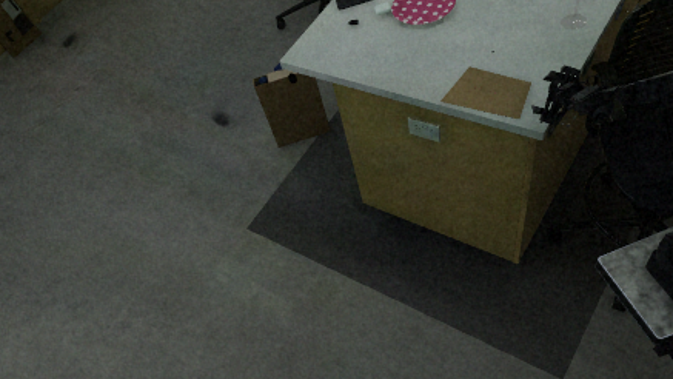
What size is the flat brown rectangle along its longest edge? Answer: 0.22 meters
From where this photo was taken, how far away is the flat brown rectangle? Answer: 1.71 meters
